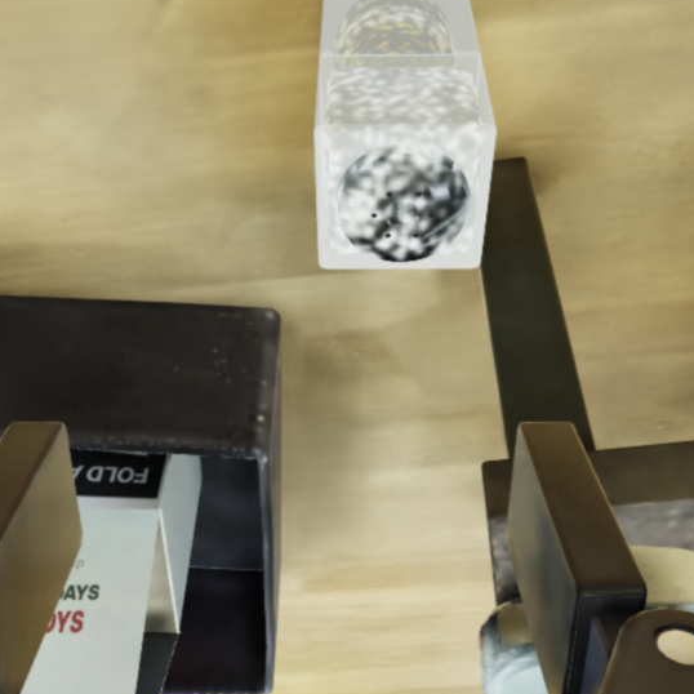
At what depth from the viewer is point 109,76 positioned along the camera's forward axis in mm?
267

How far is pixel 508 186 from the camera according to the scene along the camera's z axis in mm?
272

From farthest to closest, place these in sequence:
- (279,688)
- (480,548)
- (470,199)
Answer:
(279,688) → (480,548) → (470,199)

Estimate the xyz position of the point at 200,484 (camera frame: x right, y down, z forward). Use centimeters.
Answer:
(-6.1, 5.7, 37.7)

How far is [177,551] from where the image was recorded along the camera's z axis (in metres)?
0.32

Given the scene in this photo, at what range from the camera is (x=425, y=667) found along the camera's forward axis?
1.659 ft

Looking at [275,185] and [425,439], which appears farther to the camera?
[425,439]

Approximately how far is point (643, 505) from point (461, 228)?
0.07 meters

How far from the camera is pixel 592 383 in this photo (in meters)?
0.35

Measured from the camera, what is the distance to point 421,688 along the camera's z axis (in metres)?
0.52

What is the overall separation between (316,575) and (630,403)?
0.18 metres

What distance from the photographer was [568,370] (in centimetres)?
21.4

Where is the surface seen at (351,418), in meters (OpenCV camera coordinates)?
(0.002, 0.029, 0.366)

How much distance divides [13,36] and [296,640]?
13.44 inches

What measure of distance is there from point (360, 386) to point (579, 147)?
12.3 centimetres

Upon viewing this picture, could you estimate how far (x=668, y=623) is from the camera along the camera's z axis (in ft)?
0.29

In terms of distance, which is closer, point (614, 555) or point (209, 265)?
point (614, 555)
